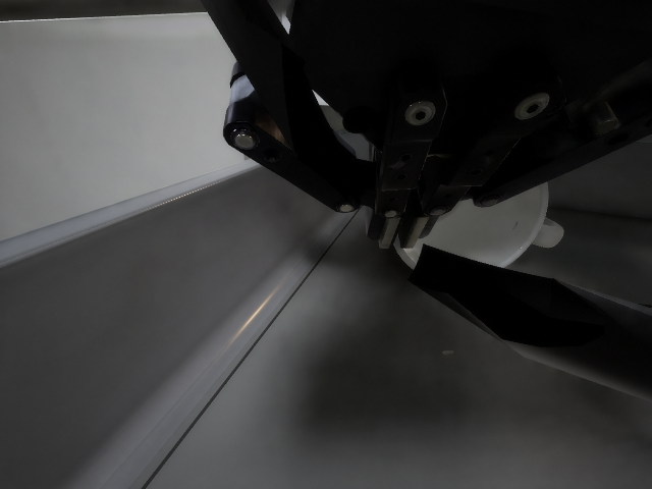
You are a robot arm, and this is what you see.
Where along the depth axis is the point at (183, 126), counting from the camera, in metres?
0.21 m
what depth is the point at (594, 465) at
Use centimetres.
9 cm
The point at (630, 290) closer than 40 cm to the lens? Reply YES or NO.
YES
